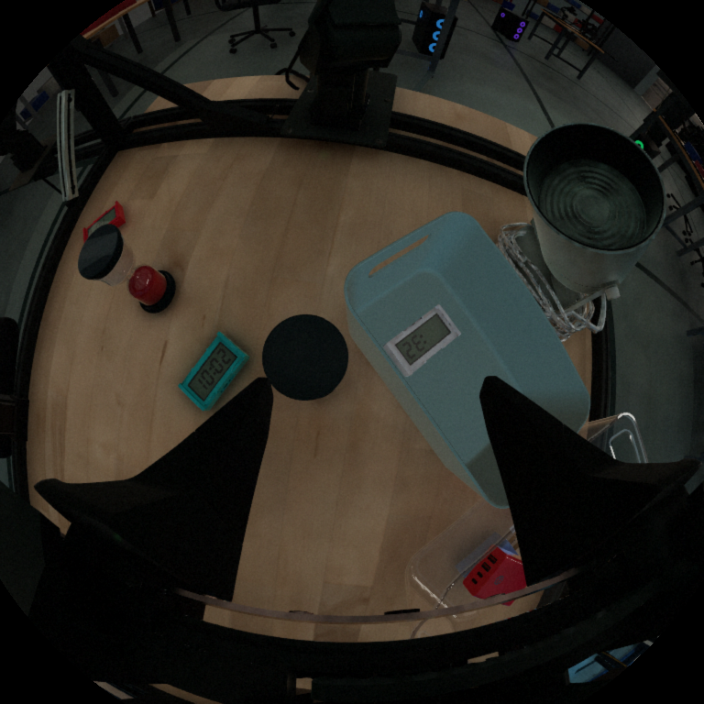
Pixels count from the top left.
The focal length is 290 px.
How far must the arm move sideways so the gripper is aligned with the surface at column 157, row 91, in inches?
9.6 in left
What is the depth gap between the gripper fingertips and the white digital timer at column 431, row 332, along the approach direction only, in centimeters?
~13.8 cm
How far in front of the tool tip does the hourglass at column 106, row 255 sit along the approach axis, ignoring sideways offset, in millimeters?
~84 mm
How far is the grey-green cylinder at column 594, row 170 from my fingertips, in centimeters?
~25.0 cm
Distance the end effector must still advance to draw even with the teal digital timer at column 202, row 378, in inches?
~3.9 in
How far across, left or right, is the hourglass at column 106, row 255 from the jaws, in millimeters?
187 mm left
